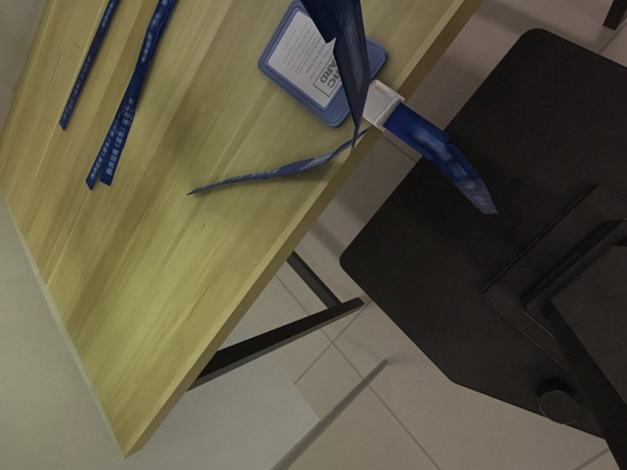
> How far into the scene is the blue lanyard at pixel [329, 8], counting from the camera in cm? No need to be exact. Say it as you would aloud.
eight centimetres
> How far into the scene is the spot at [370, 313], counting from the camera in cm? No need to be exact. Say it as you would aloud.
one hundred two centimetres
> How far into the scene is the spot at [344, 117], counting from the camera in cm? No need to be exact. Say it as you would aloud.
twenty-six centimetres
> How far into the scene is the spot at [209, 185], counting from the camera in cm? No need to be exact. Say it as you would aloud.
thirty-three centimetres
